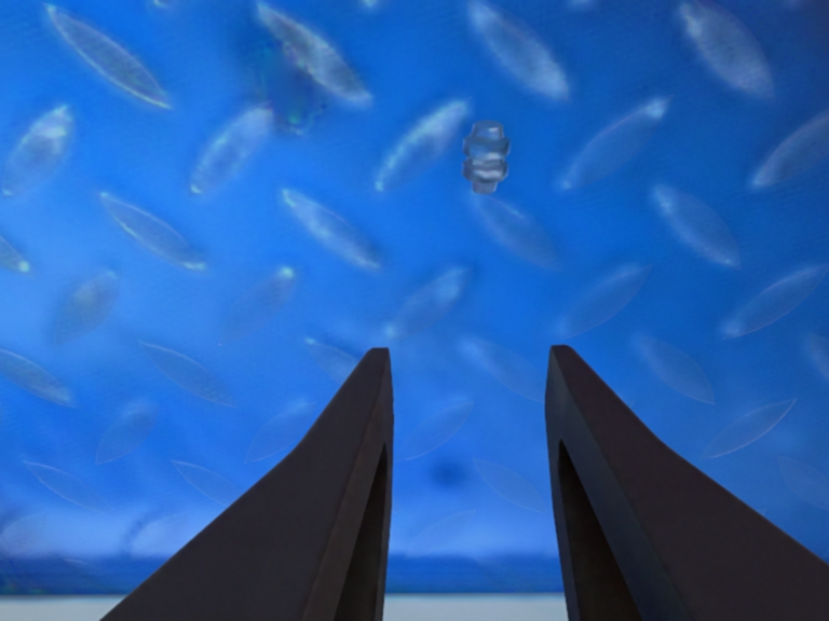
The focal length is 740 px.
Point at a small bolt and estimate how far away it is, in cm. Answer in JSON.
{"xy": [486, 135], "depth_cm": 16.3}
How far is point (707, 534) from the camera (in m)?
0.066
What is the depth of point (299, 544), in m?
0.066
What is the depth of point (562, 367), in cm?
10.5
